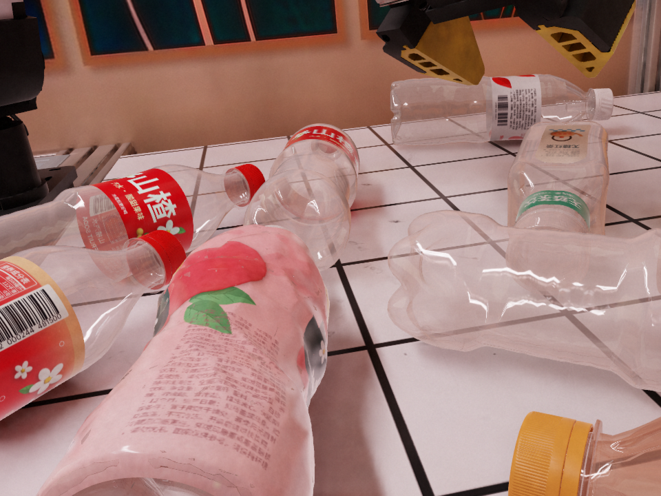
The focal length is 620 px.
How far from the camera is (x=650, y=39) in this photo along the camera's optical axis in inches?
32.61

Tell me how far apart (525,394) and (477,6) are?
18.5 centimetres

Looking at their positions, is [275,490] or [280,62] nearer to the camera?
[275,490]

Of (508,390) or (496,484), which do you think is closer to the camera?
(496,484)

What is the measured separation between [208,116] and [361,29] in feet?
0.76

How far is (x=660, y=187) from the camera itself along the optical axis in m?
0.46

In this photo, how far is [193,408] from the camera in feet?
0.49

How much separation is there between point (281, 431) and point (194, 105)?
71.2 cm

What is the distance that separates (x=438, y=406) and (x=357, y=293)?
0.11 meters

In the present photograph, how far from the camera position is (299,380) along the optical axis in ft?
0.66

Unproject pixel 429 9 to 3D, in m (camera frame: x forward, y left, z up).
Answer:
(0.320, -0.052, 0.124)

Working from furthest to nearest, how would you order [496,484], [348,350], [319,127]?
[319,127]
[348,350]
[496,484]

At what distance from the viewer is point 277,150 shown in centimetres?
69.4

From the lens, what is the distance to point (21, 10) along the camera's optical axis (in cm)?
44.9

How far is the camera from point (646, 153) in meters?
0.55

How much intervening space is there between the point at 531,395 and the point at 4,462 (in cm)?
20.9

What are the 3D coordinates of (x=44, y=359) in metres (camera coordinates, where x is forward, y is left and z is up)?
(0.259, 0.118, -0.046)

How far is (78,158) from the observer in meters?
0.75

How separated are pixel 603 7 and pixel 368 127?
1.580 feet

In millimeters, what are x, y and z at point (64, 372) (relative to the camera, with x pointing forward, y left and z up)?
(273, 115, -54)

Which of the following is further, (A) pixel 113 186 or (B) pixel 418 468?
(A) pixel 113 186

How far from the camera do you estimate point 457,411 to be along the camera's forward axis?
0.24 meters

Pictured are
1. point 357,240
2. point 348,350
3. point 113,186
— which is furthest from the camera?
point 357,240
